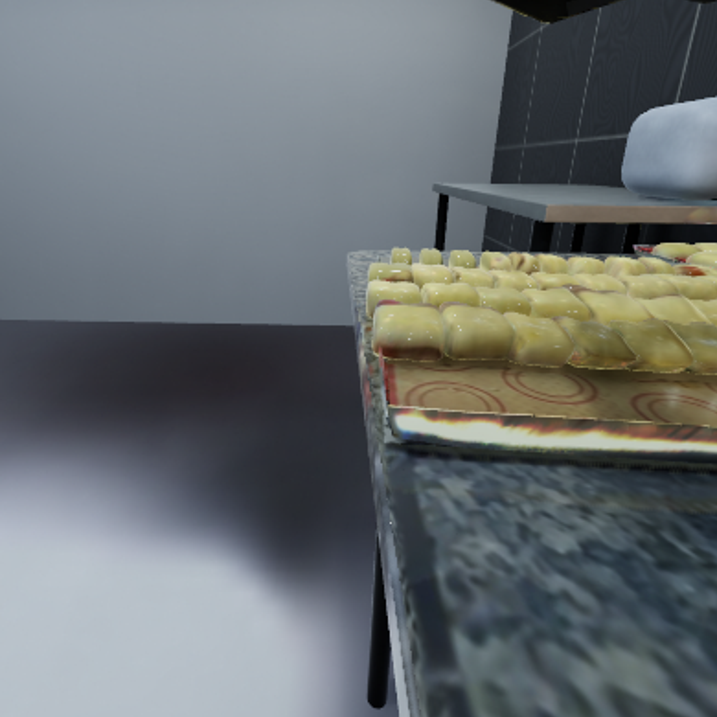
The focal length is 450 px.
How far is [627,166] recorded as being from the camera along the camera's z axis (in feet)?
2.564

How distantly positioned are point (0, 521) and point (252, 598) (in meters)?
0.712

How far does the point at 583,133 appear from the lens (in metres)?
1.428

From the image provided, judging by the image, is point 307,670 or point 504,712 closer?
point 504,712

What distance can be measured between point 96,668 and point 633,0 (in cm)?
201.6

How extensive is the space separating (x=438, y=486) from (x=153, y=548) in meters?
1.157

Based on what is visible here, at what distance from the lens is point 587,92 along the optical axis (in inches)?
54.99

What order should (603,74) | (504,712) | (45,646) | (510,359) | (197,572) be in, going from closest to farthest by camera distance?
1. (504,712)
2. (510,359)
3. (45,646)
4. (197,572)
5. (603,74)

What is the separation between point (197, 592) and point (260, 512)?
0.844 feet

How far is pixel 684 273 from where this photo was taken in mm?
456

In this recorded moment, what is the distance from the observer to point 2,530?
3.780 feet

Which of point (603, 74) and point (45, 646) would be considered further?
point (603, 74)

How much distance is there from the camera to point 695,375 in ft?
0.873

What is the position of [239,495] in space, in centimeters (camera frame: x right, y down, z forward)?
(-33.9, 35.9, 130.7)

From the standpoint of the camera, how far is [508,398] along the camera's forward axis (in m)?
0.233

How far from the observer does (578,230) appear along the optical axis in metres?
1.403

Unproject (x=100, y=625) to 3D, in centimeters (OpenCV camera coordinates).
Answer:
(-52.2, 51.6, 95.6)
